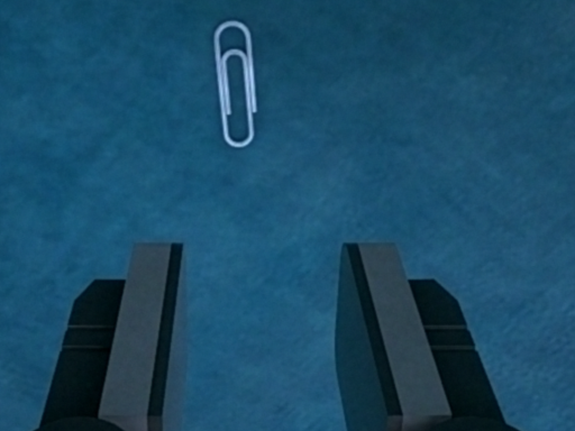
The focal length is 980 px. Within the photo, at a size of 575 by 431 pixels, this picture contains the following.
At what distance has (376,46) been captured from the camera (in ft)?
0.662

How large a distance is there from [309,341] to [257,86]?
0.224ft

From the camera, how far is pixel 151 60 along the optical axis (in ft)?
0.656

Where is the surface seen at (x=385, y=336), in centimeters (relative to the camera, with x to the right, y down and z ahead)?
(1.1, 1.4, 11.3)

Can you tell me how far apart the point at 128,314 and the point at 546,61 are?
12.4cm

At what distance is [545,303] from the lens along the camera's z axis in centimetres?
23.8

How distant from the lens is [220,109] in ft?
0.678

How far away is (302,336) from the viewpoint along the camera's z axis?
238 mm

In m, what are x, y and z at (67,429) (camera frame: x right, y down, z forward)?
(-0.022, 0.021, 0.096)

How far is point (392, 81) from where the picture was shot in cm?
20.6

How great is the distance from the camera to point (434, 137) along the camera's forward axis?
0.700ft

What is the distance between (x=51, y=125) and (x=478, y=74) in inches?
3.56

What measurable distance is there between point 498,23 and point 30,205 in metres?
0.107

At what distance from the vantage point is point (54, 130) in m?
0.206
